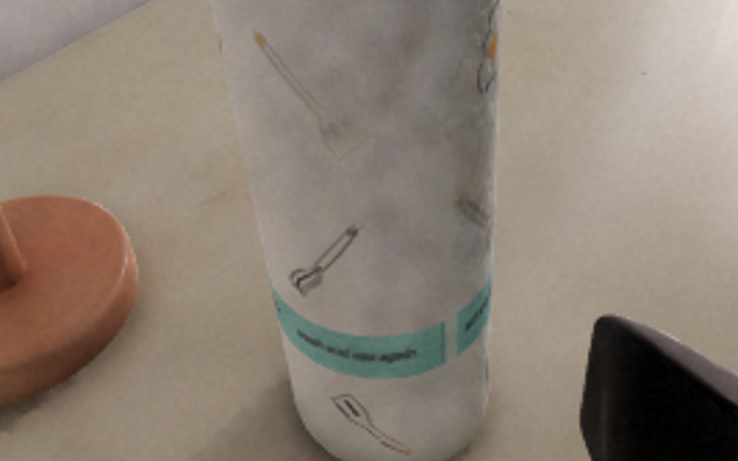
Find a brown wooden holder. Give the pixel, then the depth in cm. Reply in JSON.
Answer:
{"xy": [45, 273], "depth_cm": 35.9}

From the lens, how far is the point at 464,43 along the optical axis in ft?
0.62

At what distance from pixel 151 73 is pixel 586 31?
1.050 ft

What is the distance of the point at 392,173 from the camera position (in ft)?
0.67

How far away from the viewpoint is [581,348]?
0.35 metres

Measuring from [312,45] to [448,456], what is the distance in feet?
0.62

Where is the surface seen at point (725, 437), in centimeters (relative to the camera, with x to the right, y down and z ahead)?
(4.0, 2.3, 9.5)

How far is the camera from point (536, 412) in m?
0.32

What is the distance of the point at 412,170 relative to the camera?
0.20 m

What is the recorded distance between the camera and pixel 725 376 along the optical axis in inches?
4.06

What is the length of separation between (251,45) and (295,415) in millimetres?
185

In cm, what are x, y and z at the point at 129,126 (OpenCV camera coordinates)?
(-16.4, -7.1, 49.0)

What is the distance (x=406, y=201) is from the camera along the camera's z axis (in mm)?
212

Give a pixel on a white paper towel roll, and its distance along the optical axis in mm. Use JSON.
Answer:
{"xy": [356, 184], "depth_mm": 206}

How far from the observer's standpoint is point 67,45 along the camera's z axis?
1.901ft
